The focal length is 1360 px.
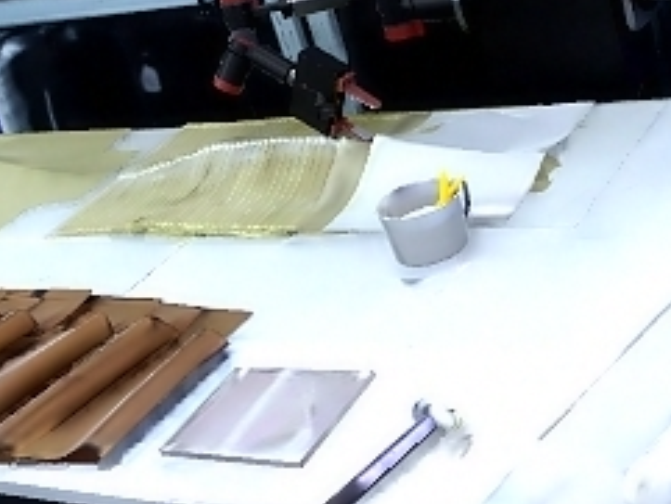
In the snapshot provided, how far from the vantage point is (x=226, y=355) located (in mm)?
2067

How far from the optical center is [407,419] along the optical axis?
1749mm

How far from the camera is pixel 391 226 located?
2109 millimetres

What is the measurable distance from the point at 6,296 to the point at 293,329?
686 mm

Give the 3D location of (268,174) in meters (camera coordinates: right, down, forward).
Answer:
(-0.122, -0.146, 2.585)

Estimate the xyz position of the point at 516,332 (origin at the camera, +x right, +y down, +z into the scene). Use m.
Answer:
(0.251, 0.112, 1.858)

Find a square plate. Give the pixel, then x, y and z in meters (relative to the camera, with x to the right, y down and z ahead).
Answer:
(240, 427), at (-0.125, 0.236, 1.839)

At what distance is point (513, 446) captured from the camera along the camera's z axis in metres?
1.618

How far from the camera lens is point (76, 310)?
2.370m

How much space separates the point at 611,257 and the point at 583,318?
6.64 inches

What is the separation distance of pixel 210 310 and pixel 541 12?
884 millimetres

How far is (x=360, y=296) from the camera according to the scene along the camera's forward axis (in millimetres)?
2104

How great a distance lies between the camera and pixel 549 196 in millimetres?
2214

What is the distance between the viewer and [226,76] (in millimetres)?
2570
